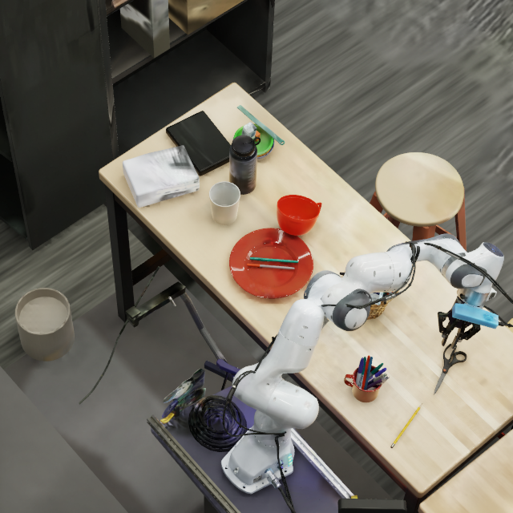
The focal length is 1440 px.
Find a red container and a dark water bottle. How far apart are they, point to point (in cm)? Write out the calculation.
Red container: at (300, 209), depth ~ 463.5 cm
Dark water bottle: at (244, 183), depth ~ 464.5 cm
Difference in the image plane ~ 19.7 cm
Depth difference = 464.5 - 463.5 = 1.0 cm
Distance = sqrt(difference in the image plane**2 + depth difference**2) = sqrt(19.7**2 + 1.0**2) = 19.7 cm
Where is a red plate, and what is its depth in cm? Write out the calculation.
Pixel: (284, 244)
Opposite edges: (229, 263), (313, 263)
Size in the image = 313 - 229 = 84 px
Actual size ~ 26.5 cm
Distance = focal length * actual size / size in the image = 1440 * 26.5 / 84 = 454.3 cm
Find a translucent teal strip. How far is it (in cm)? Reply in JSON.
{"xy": [280, 140], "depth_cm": 475.3}
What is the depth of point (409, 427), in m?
4.246
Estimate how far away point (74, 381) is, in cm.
535.3
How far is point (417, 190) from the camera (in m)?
5.105
